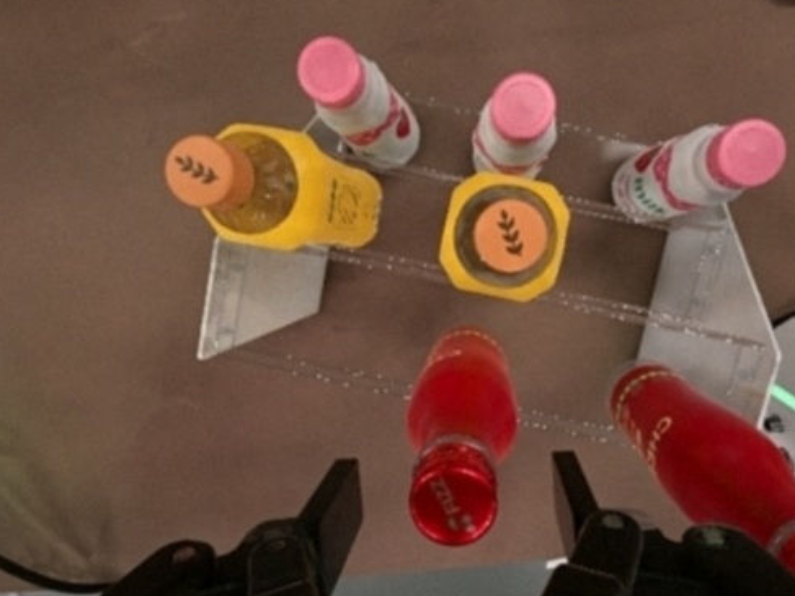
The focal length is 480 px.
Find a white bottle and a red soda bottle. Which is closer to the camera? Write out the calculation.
White bottle: at (650, 177), depth ≈ 38.2 cm
Red soda bottle: at (714, 448), depth ≈ 19.5 cm
Compare the depths: 19.5 < 38.2
Closer: red soda bottle
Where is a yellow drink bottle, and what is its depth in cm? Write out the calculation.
Position in the image: (276, 203)
Opposite edges: (284, 249), (305, 134)
Size in the image = sqrt((305 - 284)^2 + (249 - 134)^2) = 117 px
True size ≈ 6.1 cm
Distance = focal length * true size / size in the image = 480 * 6.1 / 117 = 25.0 cm
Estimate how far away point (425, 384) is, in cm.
20.4
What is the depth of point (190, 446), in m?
0.544
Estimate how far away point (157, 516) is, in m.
0.554
